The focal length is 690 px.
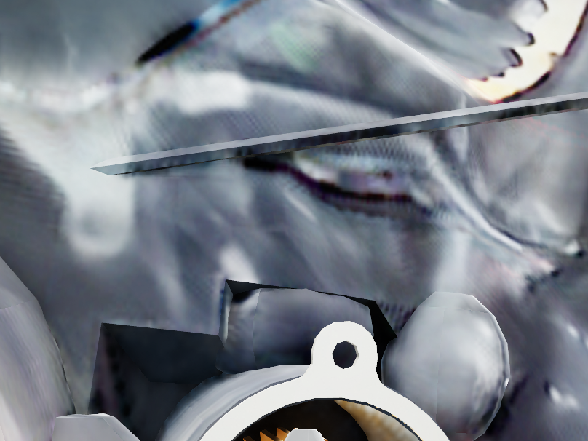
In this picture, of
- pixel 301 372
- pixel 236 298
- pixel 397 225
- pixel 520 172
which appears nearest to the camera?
pixel 301 372

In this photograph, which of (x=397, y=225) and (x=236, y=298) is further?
(x=397, y=225)

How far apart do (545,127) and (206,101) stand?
0.11 meters

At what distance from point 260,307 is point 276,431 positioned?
0.04 metres

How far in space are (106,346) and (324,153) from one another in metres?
0.07

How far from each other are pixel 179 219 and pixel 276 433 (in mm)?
57

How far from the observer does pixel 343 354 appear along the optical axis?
153 mm

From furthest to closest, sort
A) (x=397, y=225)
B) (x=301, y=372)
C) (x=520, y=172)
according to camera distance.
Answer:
(x=520, y=172)
(x=397, y=225)
(x=301, y=372)

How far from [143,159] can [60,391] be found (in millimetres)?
54

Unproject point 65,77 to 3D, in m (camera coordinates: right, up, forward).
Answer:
(-0.050, 0.031, 0.155)

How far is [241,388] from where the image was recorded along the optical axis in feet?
0.45

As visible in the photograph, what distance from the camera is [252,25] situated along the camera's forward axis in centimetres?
16.8

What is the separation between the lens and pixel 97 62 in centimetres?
15.7

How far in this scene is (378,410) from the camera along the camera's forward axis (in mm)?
132

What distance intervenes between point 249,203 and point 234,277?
0.060 feet

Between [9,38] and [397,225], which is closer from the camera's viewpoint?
[9,38]

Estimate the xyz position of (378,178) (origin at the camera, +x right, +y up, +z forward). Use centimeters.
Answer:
(2.1, 1.0, 17.3)

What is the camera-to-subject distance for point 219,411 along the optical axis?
0.13 metres

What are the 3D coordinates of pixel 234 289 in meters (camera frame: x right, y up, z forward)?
(-0.013, -0.015, 0.152)

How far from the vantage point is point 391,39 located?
7.18 inches

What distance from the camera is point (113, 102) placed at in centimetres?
15.8

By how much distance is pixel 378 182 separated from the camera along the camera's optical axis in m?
0.17

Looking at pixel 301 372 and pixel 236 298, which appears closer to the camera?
pixel 301 372
